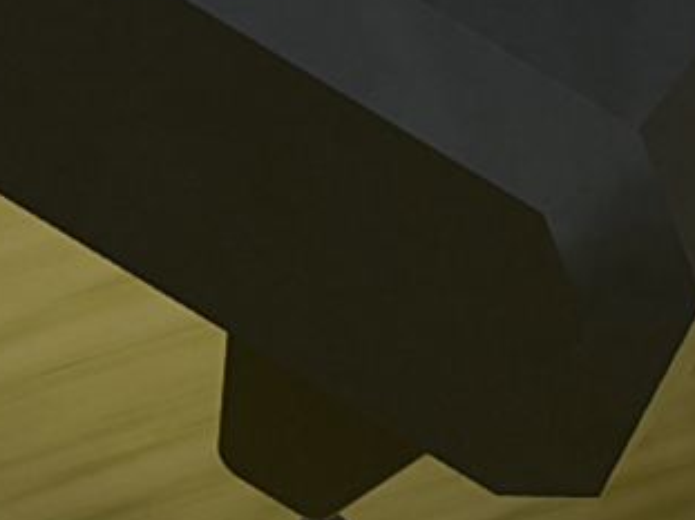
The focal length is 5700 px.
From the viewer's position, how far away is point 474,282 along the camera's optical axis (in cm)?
36.9

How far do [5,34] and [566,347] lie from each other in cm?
4.2

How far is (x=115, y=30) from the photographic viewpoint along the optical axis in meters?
0.371

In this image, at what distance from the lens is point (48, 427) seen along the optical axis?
550 millimetres

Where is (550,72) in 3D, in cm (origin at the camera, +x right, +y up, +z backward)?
(1.3, 1.2, -36.7)

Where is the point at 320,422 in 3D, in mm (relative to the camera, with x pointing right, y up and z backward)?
(-2, -14, -473)

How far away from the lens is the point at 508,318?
1.213 ft

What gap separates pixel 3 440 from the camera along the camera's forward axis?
1.800 feet

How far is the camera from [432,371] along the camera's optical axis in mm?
374

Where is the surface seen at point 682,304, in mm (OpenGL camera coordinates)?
(22, -3, -369)

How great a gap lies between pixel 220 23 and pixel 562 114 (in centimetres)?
2.3

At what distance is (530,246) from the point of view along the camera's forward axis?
36.6 cm

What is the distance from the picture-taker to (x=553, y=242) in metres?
0.365

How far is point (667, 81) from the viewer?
1.216 feet
